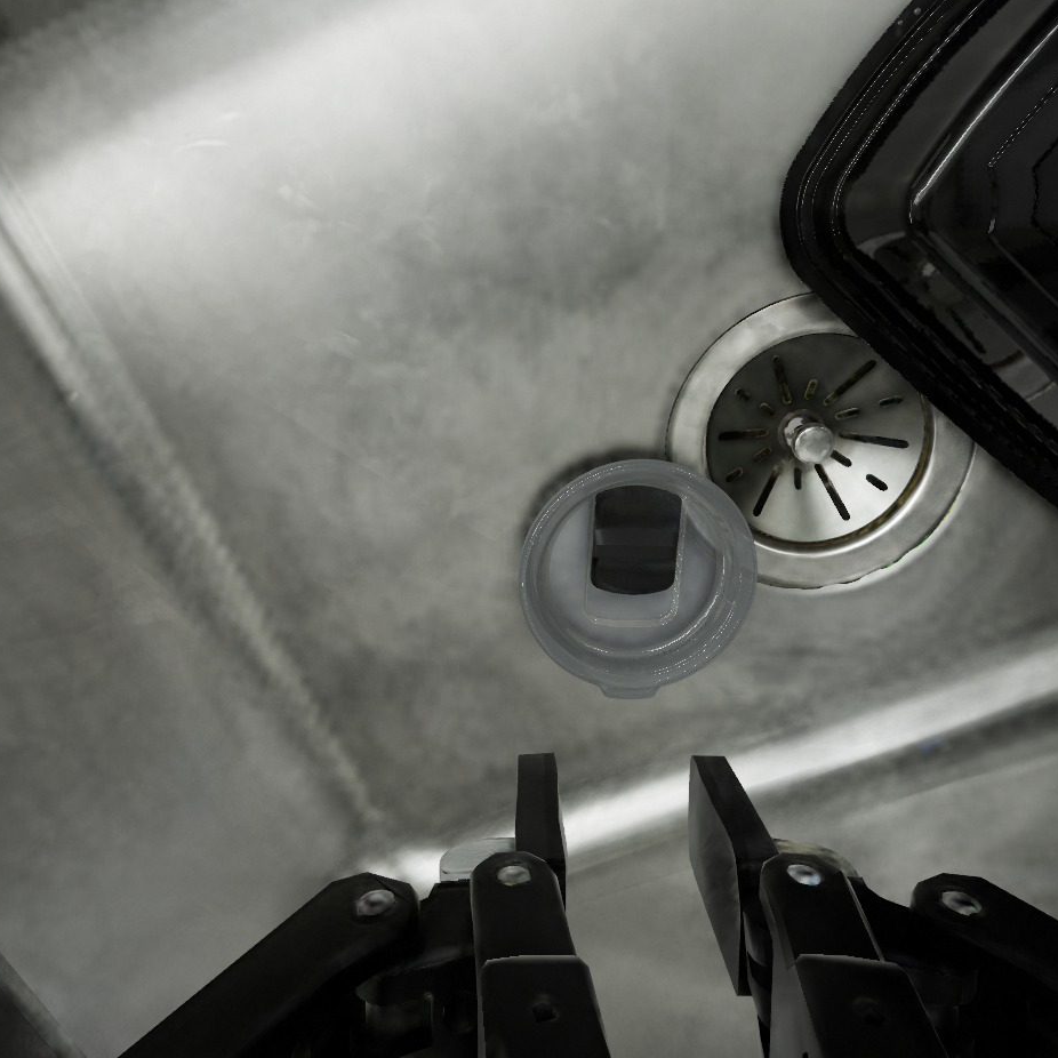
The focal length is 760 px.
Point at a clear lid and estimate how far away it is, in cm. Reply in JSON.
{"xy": [640, 586], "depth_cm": 29.2}
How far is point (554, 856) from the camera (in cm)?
11.4
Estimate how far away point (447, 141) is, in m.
0.255
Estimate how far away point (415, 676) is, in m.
0.316
